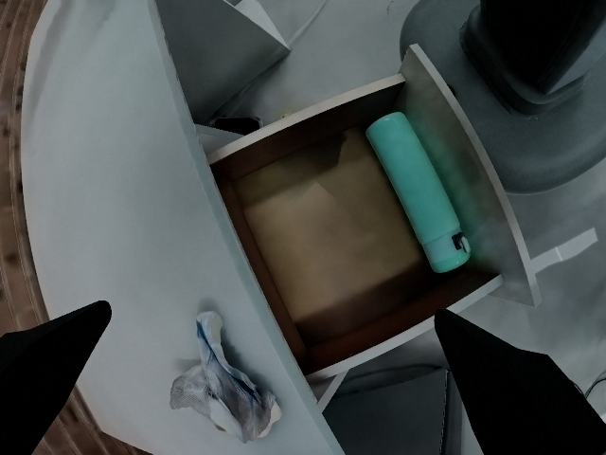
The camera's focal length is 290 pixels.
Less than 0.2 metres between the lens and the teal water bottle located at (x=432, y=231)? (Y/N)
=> N.
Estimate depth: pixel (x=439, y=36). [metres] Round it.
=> Approx. 0.48 metres.
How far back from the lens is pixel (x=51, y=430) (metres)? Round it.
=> Approx. 0.33 metres.
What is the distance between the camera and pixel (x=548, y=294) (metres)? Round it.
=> Approx. 0.64 metres.
